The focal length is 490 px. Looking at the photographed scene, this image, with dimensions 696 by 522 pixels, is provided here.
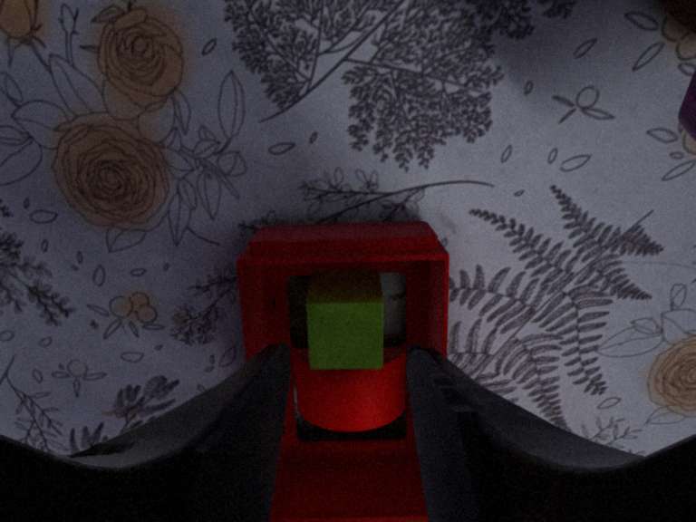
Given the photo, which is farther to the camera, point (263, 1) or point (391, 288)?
point (391, 288)

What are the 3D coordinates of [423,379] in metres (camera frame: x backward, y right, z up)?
(-0.119, 0.018, -0.029)

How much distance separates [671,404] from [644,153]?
4.36 inches

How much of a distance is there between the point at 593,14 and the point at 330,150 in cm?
9.0

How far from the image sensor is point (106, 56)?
0.503ft

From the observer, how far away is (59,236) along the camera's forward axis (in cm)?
17.7

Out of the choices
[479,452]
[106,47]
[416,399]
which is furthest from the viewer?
[106,47]

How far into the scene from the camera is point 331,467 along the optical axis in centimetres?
19.6

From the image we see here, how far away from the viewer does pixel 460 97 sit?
157 mm

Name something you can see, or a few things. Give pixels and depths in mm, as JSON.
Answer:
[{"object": "green block", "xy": [347, 337], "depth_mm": 160}]

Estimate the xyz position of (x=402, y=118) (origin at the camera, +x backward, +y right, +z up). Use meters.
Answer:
(-0.160, 0.018, 0.047)

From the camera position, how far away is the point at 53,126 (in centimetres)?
16.2

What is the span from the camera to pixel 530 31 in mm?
149

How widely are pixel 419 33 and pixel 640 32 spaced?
0.07 meters

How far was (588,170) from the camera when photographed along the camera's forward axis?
6.55 inches

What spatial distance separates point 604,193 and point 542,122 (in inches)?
1.36

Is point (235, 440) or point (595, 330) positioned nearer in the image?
point (235, 440)

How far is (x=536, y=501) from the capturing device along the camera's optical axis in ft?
0.20
